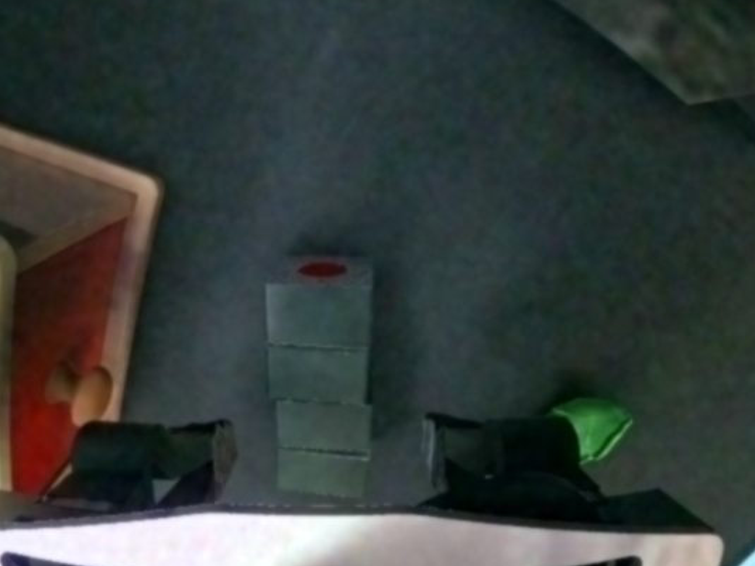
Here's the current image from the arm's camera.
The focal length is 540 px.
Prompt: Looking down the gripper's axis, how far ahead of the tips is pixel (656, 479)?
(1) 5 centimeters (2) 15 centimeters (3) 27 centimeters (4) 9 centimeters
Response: 1

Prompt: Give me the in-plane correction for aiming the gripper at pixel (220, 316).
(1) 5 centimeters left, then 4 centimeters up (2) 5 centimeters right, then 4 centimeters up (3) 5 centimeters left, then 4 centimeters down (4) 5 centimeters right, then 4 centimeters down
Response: 1

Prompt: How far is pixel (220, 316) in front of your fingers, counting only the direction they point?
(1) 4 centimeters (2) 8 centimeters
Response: 1

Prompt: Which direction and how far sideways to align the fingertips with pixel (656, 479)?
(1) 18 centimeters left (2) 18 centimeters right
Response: 2

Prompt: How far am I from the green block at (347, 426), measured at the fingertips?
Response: 1 centimeter

